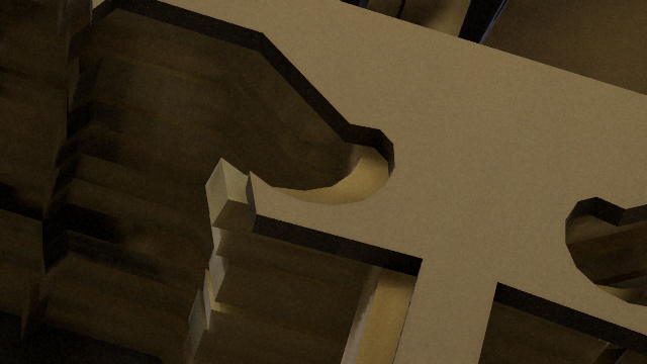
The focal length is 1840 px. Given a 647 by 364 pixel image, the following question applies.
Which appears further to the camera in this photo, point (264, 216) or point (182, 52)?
point (182, 52)

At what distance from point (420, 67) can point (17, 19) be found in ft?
0.25

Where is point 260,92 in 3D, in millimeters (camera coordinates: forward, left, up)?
(322, 11, 16)

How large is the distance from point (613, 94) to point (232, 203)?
0.07 metres

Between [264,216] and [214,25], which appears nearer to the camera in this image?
[264,216]

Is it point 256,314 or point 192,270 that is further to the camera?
point 192,270

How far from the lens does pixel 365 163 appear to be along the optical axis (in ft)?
0.99

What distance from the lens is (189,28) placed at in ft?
1.04

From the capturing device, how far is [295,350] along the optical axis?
12.42 inches

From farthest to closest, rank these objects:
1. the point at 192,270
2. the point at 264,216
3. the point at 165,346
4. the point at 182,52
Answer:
1. the point at 165,346
2. the point at 192,270
3. the point at 182,52
4. the point at 264,216

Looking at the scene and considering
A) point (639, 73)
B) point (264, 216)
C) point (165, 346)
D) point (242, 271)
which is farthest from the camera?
point (639, 73)

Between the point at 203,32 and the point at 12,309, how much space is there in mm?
102

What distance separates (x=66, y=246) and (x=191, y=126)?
0.139 ft

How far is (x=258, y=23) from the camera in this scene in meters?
0.31

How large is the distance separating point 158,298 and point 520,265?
0.11 metres

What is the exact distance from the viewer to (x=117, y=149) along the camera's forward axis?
0.35 m

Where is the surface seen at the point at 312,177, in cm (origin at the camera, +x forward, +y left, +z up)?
(32.4, 0.2, 0.1)

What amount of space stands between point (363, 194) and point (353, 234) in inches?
0.55

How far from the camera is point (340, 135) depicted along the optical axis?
0.30 metres

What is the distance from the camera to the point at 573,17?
0.45 m

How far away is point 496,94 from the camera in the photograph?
0.31m

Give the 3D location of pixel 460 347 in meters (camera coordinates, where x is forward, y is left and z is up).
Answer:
(0.273, -0.020, -0.025)

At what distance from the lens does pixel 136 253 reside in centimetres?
36.0
